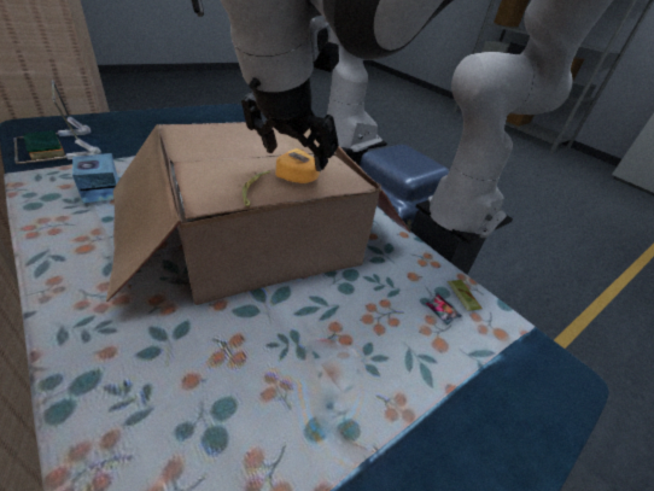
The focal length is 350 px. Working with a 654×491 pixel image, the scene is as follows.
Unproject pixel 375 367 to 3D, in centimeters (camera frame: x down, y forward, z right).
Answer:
(18.5, 54.6, 7.5)

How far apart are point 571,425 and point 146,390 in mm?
594

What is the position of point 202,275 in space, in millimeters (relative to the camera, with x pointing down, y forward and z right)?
(46, 554, -192)

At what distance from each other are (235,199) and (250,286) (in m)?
0.168

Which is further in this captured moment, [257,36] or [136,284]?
[136,284]

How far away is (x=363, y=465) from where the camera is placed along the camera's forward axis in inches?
17.42

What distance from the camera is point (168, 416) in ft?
1.501

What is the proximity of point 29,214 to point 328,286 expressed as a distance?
607 millimetres

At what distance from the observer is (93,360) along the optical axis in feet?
1.645

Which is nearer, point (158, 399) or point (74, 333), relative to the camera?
point (158, 399)

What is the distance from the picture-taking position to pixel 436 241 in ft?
2.926

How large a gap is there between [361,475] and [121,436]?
28.8cm

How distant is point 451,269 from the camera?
0.744 m

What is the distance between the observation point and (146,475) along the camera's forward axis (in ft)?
1.343

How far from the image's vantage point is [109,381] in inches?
18.92

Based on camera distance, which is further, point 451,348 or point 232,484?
point 451,348

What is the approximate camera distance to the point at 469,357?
1.897 ft
